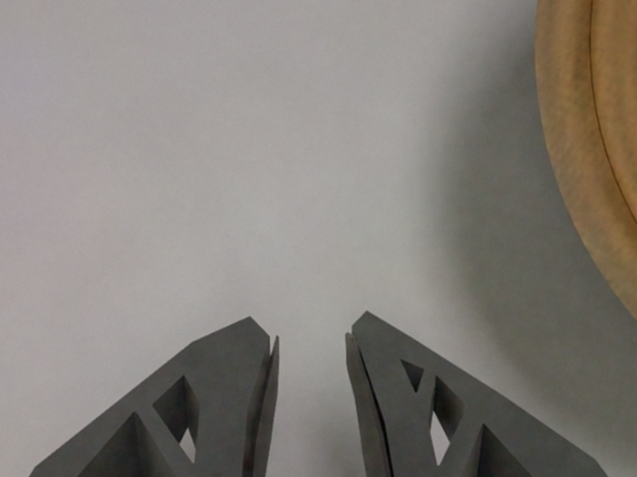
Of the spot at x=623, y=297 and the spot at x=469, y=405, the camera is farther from the spot at x=623, y=297.
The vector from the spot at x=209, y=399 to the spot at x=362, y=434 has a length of 1.9 centimetres.
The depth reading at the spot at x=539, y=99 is 12.8 centimetres.
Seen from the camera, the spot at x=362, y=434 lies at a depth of 11.2 centimetres.
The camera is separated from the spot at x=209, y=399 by 10.5 centimetres.
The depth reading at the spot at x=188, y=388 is 11.0 centimetres.
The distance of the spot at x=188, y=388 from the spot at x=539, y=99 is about 6.0 centimetres.
